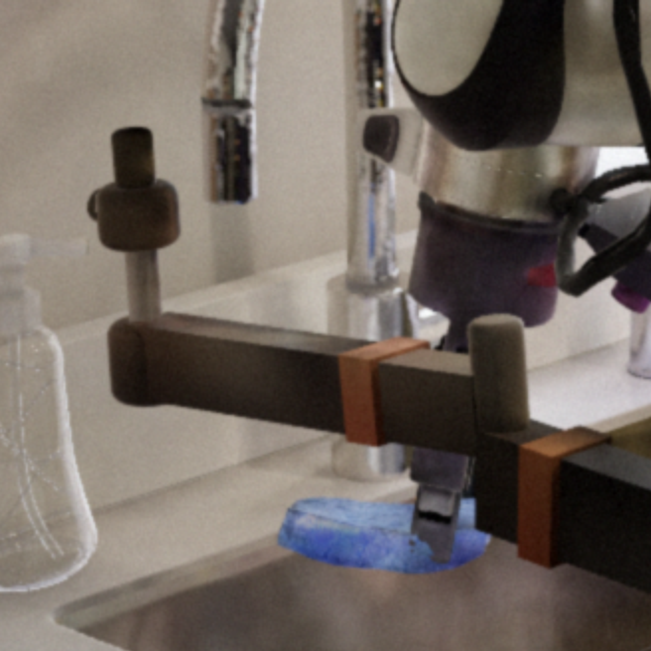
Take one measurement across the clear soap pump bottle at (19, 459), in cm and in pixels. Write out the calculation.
Actual size ≈ 13.7 cm
Edges: (7, 333), (32, 589)
Size in the image = √((32 − 7)² + (589 − 333)²) = 257 px
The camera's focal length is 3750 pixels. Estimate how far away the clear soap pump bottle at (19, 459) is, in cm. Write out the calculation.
Distance from the camera = focal length × actual size / size in the image = 3750 × 13.7 / 257 = 199.9 cm
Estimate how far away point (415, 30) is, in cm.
166.5
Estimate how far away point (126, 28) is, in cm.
208.1
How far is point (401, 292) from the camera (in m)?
2.125
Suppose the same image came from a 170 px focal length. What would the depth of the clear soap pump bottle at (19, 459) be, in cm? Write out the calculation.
Distance from the camera = focal length × actual size / size in the image = 170 × 13.7 / 257 = 9.1 cm
